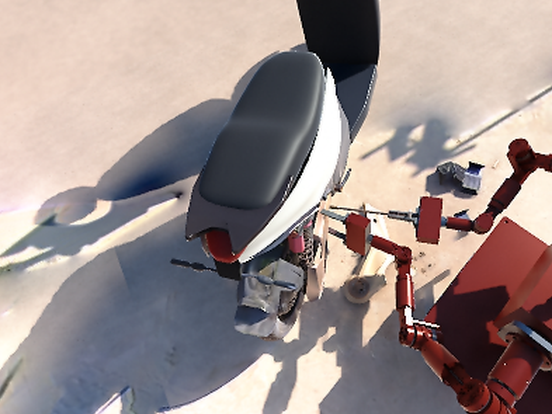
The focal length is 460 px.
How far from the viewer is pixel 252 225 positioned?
1141 mm

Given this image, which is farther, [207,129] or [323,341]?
[207,129]

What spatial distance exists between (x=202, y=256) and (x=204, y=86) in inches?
35.15

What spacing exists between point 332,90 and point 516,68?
1247 millimetres

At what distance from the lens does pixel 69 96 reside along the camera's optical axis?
7.768 feet

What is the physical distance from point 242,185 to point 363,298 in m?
0.815

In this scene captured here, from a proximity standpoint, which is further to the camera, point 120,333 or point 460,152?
point 460,152

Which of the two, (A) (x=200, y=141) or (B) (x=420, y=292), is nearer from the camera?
(B) (x=420, y=292)

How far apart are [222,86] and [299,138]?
3.827 ft

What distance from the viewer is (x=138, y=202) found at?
207.6 cm

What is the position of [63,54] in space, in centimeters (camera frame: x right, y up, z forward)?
(-112.2, 81.7, 249.0)

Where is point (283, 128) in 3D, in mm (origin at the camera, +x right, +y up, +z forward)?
(21, 222, 1279)

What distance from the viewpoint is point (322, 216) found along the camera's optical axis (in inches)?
62.43

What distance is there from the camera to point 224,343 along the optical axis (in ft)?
5.849

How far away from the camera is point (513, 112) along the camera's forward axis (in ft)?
6.751

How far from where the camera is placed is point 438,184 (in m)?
1.960

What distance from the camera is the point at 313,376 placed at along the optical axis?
5.553ft

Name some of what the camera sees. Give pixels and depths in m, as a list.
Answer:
- scooter seat (249,176): 1.207 m
